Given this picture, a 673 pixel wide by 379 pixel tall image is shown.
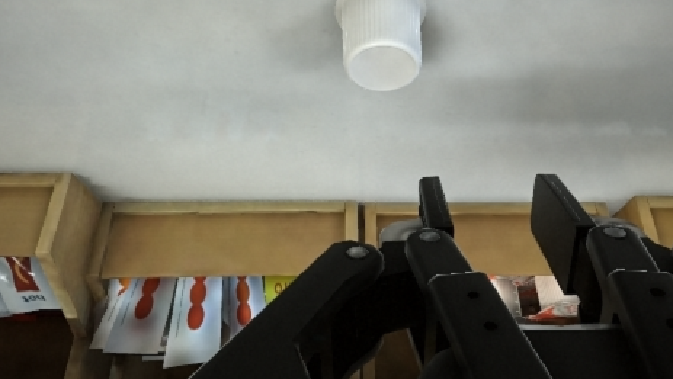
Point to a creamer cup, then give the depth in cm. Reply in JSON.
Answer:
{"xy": [378, 64], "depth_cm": 18.1}

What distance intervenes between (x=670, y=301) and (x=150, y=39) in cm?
20.1

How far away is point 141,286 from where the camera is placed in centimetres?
33.1

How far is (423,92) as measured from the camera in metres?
0.240

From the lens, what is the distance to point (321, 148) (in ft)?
0.941

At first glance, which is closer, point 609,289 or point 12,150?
point 609,289

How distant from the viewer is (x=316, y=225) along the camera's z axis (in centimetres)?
34.0

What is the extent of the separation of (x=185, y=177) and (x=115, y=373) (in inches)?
5.74

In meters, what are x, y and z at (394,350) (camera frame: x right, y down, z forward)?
(0.051, 0.139, 0.447)

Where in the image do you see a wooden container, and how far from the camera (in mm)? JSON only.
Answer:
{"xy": [252, 244], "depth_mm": 336}

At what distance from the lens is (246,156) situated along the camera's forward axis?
0.295 m

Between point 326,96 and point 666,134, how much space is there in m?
0.185

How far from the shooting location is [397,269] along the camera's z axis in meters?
0.122

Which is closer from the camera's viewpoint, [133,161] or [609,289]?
[609,289]

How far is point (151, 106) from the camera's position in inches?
10.06

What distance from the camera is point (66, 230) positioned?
0.308m

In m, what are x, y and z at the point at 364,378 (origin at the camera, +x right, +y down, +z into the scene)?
(0.019, 0.127, 0.352)

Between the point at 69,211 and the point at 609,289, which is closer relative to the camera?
the point at 609,289

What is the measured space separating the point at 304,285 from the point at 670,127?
0.244m
